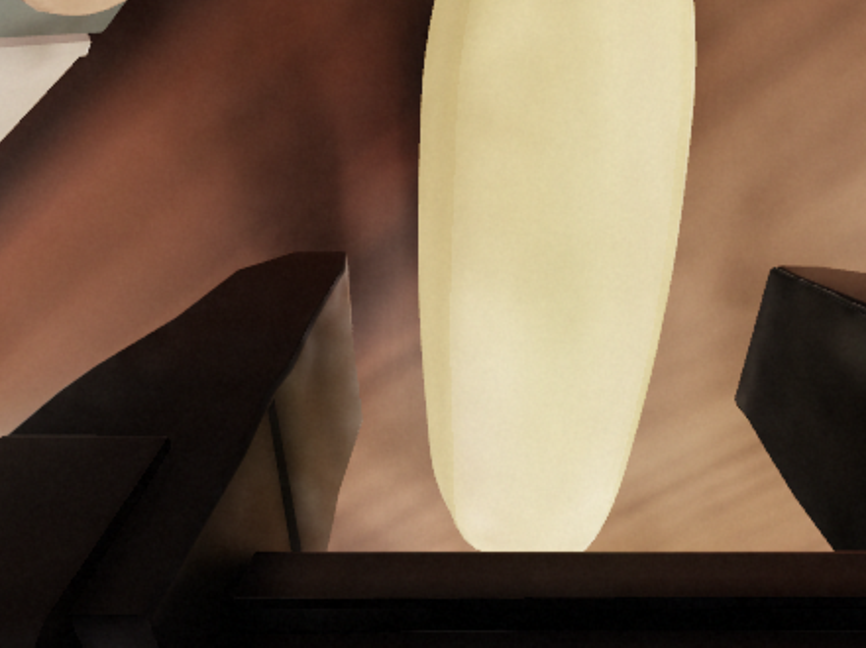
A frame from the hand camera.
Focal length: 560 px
- claw tip to the surface at column 71, row 338 distance: 0.08 m
- Gripper-view vertical move to the surface at column 623, row 542: down
- L/R offset from the jaws to the surface at column 760, row 546: right by 0.05 m
- the surface at column 623, row 542 side relative to gripper (left/right): right
- gripper line to the surface at column 760, row 546, vertical (wrist cam): down by 0.06 m
- the surface at column 760, row 546 camera distance: 0.11 m
- the surface at column 623, row 542 z distance from camera: 0.11 m
